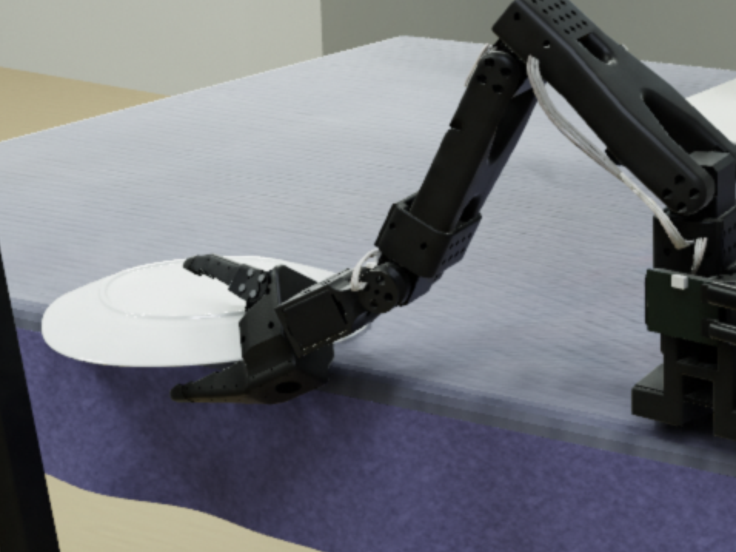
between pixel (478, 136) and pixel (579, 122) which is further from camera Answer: pixel (579, 122)
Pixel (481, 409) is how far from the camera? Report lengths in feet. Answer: 5.0 ft
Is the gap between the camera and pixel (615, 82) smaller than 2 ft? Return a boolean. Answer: false
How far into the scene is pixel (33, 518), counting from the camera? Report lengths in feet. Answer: 5.2 ft
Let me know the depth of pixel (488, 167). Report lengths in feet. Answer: 5.0 ft
